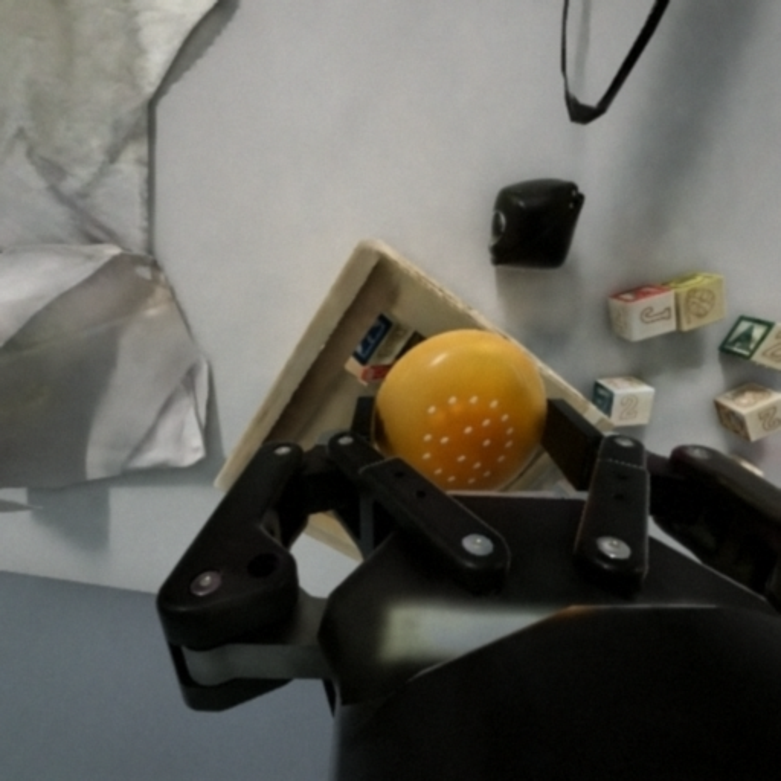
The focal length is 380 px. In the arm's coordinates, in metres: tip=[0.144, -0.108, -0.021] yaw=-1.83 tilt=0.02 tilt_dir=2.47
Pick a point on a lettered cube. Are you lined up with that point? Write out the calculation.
Lettered cube: pixel (743, 420)
Where the gripper would land: (451, 401)
Offset right in the image ≈ 0.246 m
Offset up in the image ≈ -0.058 m
Image right, in the arm's axes = (cos(yaw), sin(yaw)) = (cos(-1.83), sin(-1.83)) = (-0.256, -0.967)
Image up, in the arm's axes = (-sin(yaw), cos(yaw)) = (0.967, -0.256)
Move = offset right × image right + offset up × image up = 0.246 × (-0.256, -0.967) + (-0.058) × (0.967, -0.256) = (-0.119, -0.223) m
New position = tip + move = (0.144, -0.108) + (-0.119, -0.223) = (0.025, -0.331) m
Length of the move = √((-0.119)² + (-0.223)²) = 0.253 m
Lined up (within 0.02 m)? 0.253 ≥ 0.02, so no
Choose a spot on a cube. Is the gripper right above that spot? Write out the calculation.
Cube: pixel (617, 392)
Where the gripper would land: (451, 401)
Offset right in the image ≈ 0.142 m
Offset up in the image ≈ -0.035 m (as if seen from straight overhead; perspective puts the point's pixel above the landing spot)
Image right, in the arm's axes = (cos(yaw), sin(yaw)) = (cos(-1.83), sin(-1.83)) = (-0.256, -0.967)
Image up, in the arm's axes = (-sin(yaw), cos(yaw)) = (0.967, -0.256)
Move = offset right × image right + offset up × image up = 0.142 × (-0.256, -0.967) + (-0.035) × (0.967, -0.256) = (-0.070, -0.128) m
New position = tip + move = (0.144, -0.108) + (-0.070, -0.128) = (0.074, -0.236) m
Length of the move = √((-0.070)² + (-0.128)²) = 0.146 m
Lined up (within 0.02 m)? 0.146 ≥ 0.02, so no
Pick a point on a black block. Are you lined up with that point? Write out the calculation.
Black block: pixel (551, 212)
Where the gripper would land: (451, 401)
Offset right in the image ≈ 0.065 m
Offset up in the image ≈ 0.088 m
Image right, in the arm's axes = (cos(yaw), sin(yaw)) = (cos(-1.83), sin(-1.83)) = (-0.256, -0.967)
Image up, in the arm's axes = (-sin(yaw), cos(yaw)) = (0.967, -0.256)
Move = offset right × image right + offset up × image up = 0.065 × (-0.256, -0.967) + 0.088 × (0.967, -0.256) = (0.068, -0.085) m
New position = tip + move = (0.144, -0.108) + (0.068, -0.085) = (0.212, -0.193) m
Length of the move = √(0.068² + (-0.085)²) = 0.109 m
Lined up (within 0.02 m)? 0.109 ≥ 0.02, so no
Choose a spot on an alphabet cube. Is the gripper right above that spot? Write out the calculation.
Alphabet cube: pixel (699, 302)
Where the gripper would land: (451, 401)
Offset right in the image ≈ 0.184 m
Offset up in the image ≈ 0.032 m
Image right, in the arm's axes = (cos(yaw), sin(yaw)) = (cos(-1.83), sin(-1.83)) = (-0.256, -0.967)
Image up, in the arm's axes = (-sin(yaw), cos(yaw)) = (0.967, -0.256)
Move = offset right × image right + offset up × image up = 0.184 × (-0.256, -0.967) + 0.032 × (0.967, -0.256) = (-0.016, -0.186) m
New position = tip + move = (0.144, -0.108) + (-0.016, -0.186) = (0.128, -0.294) m
Length of the move = √((-0.016)² + (-0.186)²) = 0.187 m
Lined up (within 0.02 m)? 0.187 ≥ 0.02, so no
